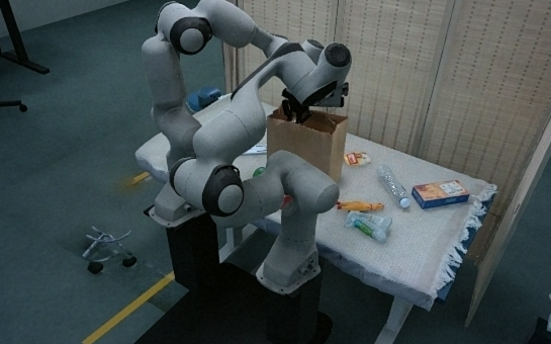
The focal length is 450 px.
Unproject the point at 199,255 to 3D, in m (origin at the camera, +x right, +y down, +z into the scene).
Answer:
(-0.303, 0.334, 1.818)

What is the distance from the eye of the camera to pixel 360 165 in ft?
6.464

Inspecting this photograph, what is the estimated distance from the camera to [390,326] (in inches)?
81.58

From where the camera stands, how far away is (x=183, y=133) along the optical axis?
144.7cm

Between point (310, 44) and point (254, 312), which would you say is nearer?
point (310, 44)

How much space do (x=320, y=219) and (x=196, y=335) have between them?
76.4cm

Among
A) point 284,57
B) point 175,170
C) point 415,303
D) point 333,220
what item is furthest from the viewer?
point 333,220

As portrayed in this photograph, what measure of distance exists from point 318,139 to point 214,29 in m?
0.543

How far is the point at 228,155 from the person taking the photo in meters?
1.055

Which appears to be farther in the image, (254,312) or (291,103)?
(254,312)

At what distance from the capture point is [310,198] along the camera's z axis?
1.227 meters

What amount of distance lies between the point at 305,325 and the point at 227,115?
92.5 cm

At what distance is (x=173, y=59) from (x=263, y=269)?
0.695 m

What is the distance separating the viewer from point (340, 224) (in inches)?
65.51

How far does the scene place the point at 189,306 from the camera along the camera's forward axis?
80.50 inches

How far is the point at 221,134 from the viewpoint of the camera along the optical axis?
40.89 inches

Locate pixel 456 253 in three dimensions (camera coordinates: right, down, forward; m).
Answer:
(0.630, 0.283, 1.548)
